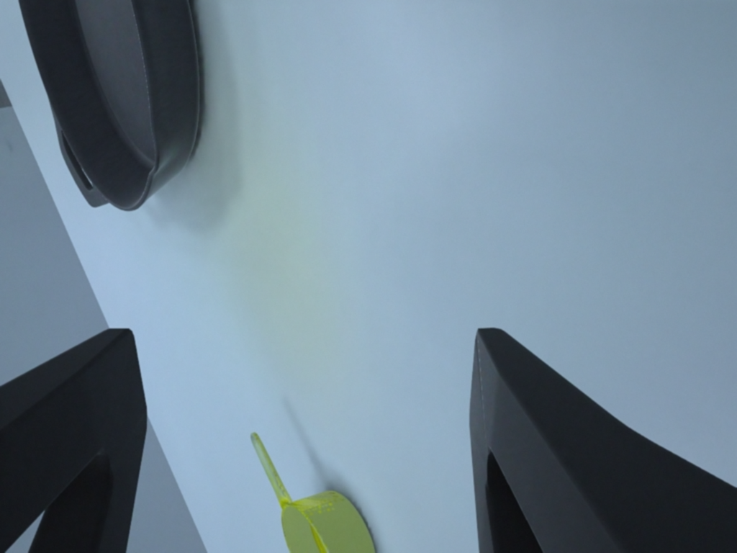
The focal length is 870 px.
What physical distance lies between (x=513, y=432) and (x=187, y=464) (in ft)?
2.215

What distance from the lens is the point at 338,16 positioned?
1.046ft

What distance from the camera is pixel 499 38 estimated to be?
25.2 cm

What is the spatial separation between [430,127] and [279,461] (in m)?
0.293

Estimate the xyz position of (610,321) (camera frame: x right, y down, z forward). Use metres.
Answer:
(0.070, 0.013, 0.250)

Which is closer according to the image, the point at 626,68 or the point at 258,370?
the point at 626,68

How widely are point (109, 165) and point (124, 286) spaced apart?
0.583ft

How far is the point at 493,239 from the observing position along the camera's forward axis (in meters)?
0.284

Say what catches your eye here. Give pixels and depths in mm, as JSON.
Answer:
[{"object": "black cast iron frying pan", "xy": [121, 76], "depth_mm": 532}]

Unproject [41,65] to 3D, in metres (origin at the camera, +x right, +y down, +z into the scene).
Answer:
(-0.216, -0.139, 0.573)

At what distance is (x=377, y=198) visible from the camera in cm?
33.6

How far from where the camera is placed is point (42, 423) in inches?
2.88

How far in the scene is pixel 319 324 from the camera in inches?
16.39

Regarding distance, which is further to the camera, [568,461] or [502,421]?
[502,421]

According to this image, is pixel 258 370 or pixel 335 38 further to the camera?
pixel 258 370

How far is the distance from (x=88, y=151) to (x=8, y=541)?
1.733ft

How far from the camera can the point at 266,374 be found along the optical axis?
49.7 centimetres

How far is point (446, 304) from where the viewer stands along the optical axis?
31.9cm
